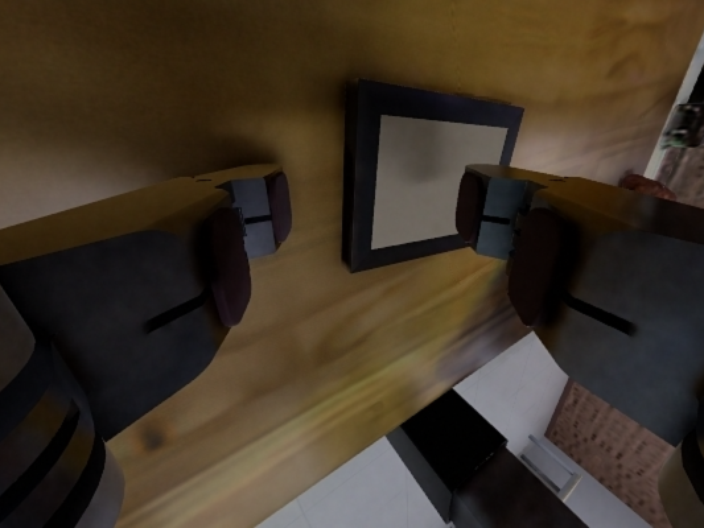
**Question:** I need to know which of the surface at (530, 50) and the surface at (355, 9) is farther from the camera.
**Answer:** the surface at (530, 50)

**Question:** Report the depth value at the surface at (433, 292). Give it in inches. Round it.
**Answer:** 11 inches

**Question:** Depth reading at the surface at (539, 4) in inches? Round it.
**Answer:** 8 inches

